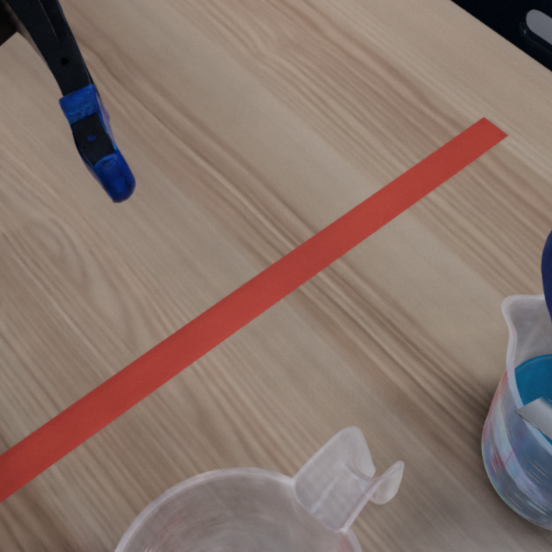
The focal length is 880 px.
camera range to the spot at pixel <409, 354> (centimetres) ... 45.9
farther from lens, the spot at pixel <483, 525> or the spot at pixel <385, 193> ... spot at pixel <385, 193>
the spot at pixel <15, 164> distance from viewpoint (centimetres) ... 52.9
